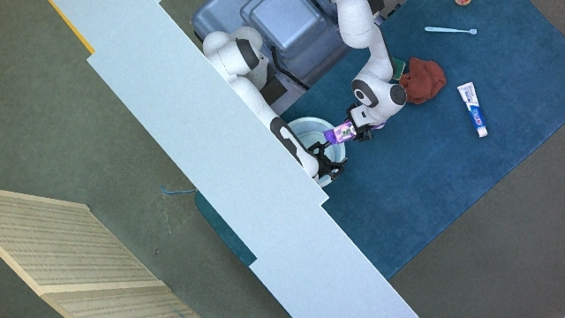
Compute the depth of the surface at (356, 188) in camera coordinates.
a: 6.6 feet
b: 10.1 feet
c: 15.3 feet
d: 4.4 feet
c
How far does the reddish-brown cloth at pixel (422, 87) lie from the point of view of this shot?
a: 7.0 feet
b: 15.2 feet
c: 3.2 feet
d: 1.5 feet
b
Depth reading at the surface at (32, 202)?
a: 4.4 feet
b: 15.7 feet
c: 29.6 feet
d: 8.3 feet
b
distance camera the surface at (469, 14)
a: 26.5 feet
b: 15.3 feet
b
